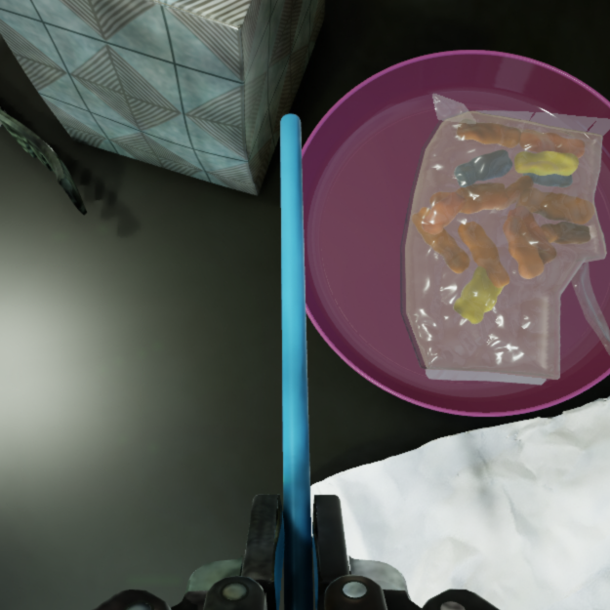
[INFO] three-part gripper move to the clear candy package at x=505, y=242 (centimetres): right by 9.9; up by 5.6; forward by 15.8
